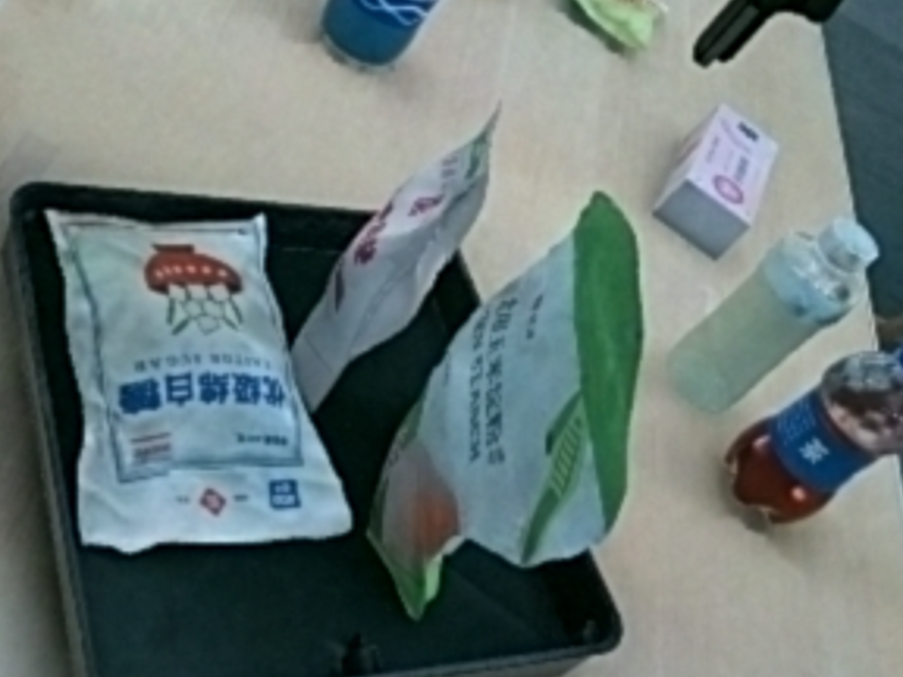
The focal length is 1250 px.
Operator: To grasp the bottle near x=741, y=327, what opening width is needed? Answer in a sentence.
Robot: A grasp on the bottle near x=741, y=327 requires a jaw opening of about 5.1 cm.
